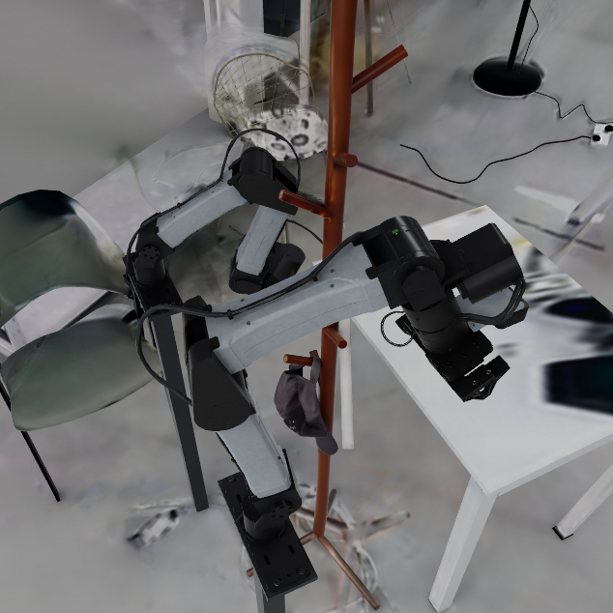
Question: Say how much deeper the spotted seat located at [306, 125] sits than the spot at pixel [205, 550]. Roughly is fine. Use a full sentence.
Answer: The depth of the spotted seat located at [306, 125] minus the depth of the spot at pixel [205, 550] comes out to 0.9 metres.

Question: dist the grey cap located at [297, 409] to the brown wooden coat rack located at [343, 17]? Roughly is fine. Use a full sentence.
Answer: The 3D distance between the grey cap located at [297, 409] and the brown wooden coat rack located at [343, 17] comes to 0.8 metres.

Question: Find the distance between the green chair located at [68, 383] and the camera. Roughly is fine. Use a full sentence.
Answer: The z-distance from the camera to the green chair located at [68, 383] is 1.9 metres.

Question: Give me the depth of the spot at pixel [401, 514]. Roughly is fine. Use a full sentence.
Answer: Relative to the camera, the spot at pixel [401, 514] sits at a depth of 2.1 metres.

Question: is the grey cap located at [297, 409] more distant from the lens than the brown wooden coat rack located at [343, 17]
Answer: yes

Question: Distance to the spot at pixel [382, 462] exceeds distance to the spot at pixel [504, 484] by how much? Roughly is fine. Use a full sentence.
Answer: Measured from the camera, the spot at pixel [382, 462] sits behind the spot at pixel [504, 484] by 0.9 metres.

